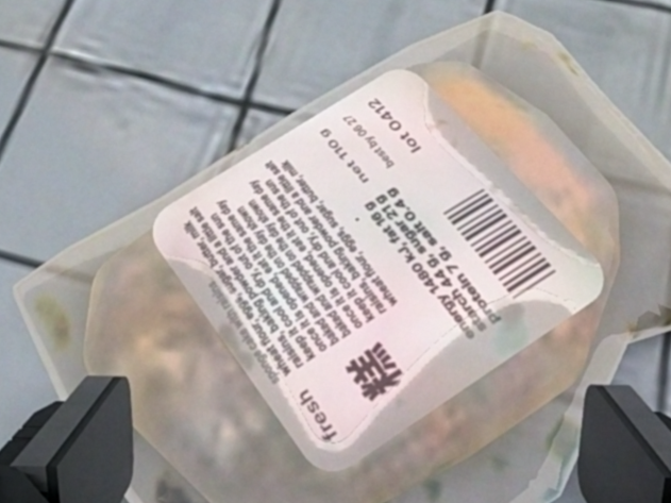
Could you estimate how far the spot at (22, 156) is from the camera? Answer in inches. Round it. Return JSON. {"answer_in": 8}
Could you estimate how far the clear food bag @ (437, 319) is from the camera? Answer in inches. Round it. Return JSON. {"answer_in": 6}
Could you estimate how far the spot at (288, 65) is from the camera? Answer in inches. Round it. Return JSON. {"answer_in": 8}
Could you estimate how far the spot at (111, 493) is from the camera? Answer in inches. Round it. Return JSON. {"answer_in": 5}
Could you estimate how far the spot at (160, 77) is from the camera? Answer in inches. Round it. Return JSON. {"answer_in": 8}
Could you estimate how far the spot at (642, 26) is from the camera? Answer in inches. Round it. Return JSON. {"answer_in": 8}
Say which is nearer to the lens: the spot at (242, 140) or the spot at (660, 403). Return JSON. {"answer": "spot at (660, 403)"}
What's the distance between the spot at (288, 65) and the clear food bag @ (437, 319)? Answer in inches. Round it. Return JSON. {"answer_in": 4}
